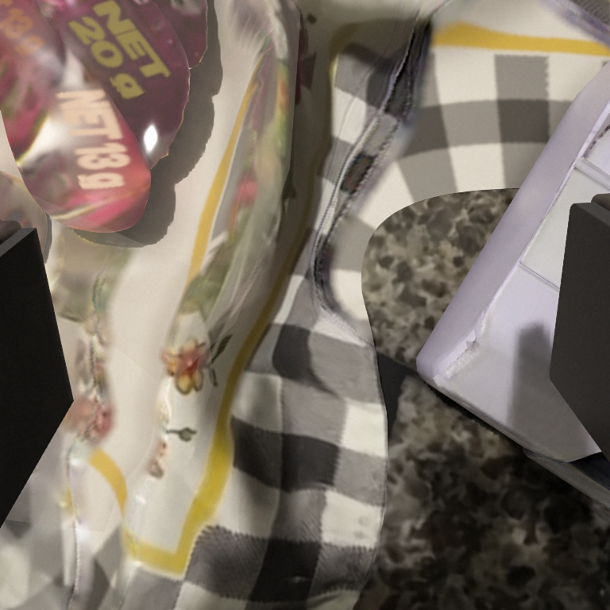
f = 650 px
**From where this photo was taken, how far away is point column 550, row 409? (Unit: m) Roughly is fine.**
0.18m

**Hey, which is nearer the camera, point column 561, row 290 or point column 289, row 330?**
point column 561, row 290

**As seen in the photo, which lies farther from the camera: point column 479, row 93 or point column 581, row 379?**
point column 479, row 93

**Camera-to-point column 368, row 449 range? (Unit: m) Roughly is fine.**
0.22m

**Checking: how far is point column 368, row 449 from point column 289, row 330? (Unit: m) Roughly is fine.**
0.05m

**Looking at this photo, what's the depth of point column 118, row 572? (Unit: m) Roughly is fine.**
0.20m

